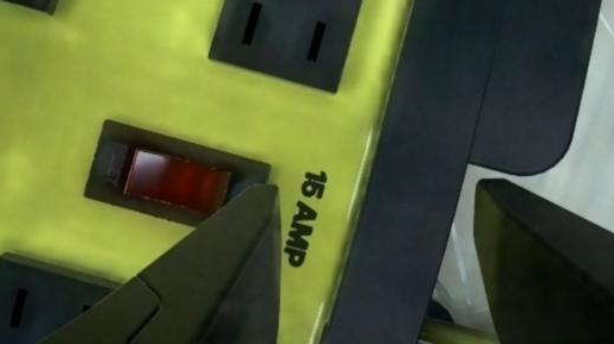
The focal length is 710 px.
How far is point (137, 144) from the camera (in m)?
0.133
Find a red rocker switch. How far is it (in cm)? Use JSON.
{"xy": [172, 186], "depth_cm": 13.2}
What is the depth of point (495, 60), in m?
0.136
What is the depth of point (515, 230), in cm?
8.7
